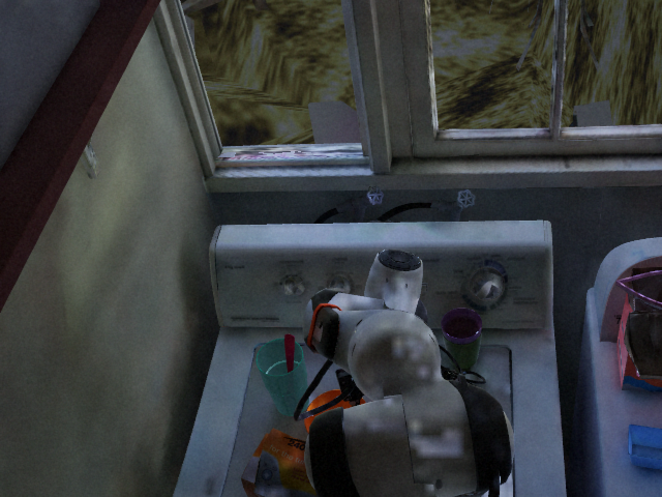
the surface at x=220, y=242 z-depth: 1.70 m
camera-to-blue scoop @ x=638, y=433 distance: 1.44 m
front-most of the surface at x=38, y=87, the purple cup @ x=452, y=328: the surface at x=38, y=87
